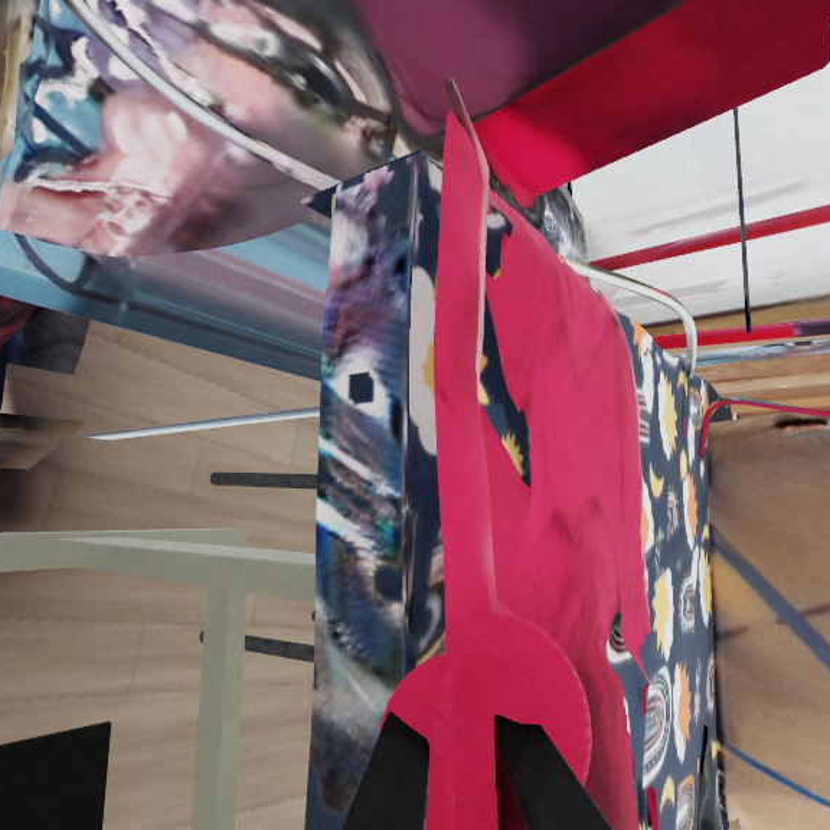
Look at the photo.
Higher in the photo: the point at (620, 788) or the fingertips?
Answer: the fingertips
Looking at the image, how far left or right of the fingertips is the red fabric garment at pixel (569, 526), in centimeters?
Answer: 4.3 centimeters right
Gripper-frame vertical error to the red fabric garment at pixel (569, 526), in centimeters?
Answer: 2.2 centimeters down
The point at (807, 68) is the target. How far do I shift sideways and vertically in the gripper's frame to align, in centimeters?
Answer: 17.7 centimeters right / 10.9 centimeters up
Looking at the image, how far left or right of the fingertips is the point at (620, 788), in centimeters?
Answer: 6.4 centimeters right
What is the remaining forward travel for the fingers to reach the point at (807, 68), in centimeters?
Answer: 24.3 centimeters
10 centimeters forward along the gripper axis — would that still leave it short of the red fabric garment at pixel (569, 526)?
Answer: no
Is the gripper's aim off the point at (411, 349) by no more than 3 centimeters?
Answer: no
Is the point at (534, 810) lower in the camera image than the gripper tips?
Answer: yes
